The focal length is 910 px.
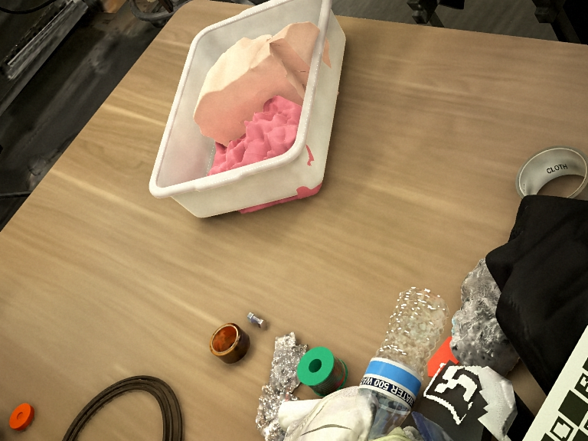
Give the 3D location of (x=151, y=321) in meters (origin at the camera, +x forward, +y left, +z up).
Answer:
(1.311, 0.204, -0.144)

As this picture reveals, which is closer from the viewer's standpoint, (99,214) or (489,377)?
(489,377)

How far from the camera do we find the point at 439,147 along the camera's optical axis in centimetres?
121.0

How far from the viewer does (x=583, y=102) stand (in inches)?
44.25

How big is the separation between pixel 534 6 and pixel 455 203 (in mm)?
1395

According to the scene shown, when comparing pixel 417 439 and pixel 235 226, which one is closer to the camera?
pixel 417 439

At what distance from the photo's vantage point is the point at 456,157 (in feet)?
3.881

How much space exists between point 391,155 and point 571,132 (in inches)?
9.76

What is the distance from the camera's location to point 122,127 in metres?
1.663

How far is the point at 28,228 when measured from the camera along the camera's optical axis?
163.1 cm

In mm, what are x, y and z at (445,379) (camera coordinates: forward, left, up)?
(968, -161, -168)

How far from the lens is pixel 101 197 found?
156.6cm

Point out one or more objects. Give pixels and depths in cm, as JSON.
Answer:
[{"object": "dark cable coil", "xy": [91, 403], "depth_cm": 126.4}, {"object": "green spool", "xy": [322, 360], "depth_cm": 106.0}, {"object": "short hollow cylinder", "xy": [239, 337], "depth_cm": 116.5}, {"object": "crumpled silver wrapper", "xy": [290, 379], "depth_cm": 110.9}, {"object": "orange disc", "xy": [27, 414], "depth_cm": 132.2}, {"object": "plastic water bottle", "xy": [377, 403], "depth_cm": 95.9}]

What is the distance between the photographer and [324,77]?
4.373ft

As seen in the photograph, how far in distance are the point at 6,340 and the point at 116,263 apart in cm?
22.6

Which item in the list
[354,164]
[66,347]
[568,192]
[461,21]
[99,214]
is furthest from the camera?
[461,21]

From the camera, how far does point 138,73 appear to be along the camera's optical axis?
1747 mm

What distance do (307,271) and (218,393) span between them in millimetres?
196
